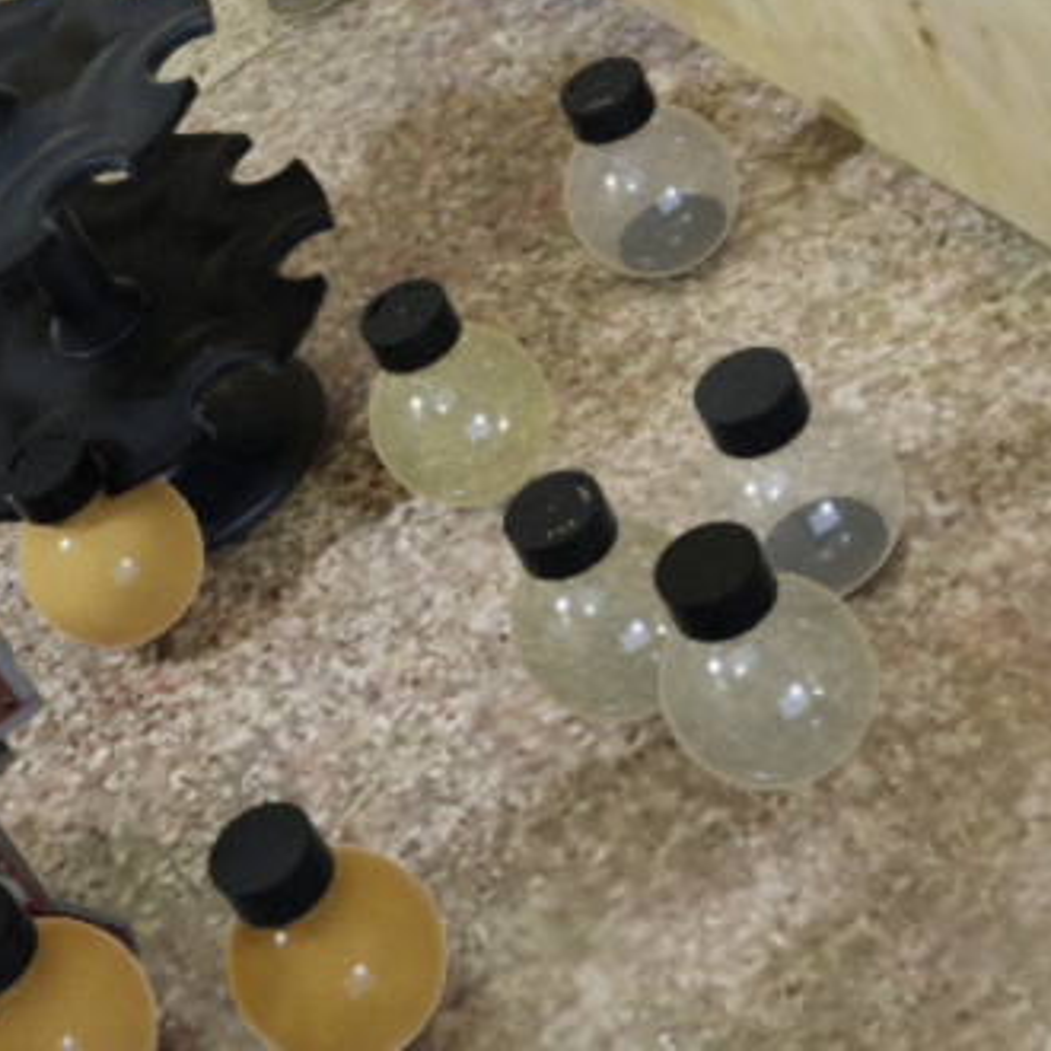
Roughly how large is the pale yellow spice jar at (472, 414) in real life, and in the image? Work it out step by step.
Actual span ≈ 8.0 cm
Opposite edges: (385, 465), (544, 373)
Span in pixels = √((544 − 385)² + (465 − 373)²) = 184 px
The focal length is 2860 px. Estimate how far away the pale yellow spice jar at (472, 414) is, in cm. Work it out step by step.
Depth = focal length × actual span / span in pixels = 2860 × 8.0 / 184 = 124.3 cm
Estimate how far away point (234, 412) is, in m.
1.362
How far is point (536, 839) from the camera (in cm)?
111.1
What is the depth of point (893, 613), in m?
1.123
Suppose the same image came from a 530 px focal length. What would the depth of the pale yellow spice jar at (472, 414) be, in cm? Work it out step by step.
Depth = focal length × actual span / span in pixels = 530 × 8.0 / 184 = 23.0 cm
